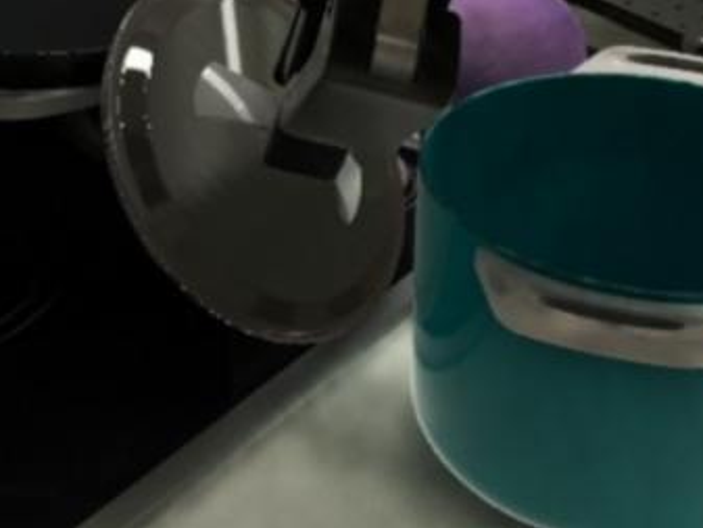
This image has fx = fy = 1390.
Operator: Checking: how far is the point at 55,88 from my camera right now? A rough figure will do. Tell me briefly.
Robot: I'd estimate 0.38 m.
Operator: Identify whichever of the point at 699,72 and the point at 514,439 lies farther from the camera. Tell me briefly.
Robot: The farther one is the point at 699,72.
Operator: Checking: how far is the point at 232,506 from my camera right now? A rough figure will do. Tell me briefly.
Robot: I'd say 0.35 m.
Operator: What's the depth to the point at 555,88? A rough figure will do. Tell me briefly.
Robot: It's 0.38 m away.
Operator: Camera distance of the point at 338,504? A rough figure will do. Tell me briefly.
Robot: It's about 0.35 m away.
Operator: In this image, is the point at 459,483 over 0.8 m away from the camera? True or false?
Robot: False
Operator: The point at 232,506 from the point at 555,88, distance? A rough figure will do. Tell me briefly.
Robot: ~0.14 m
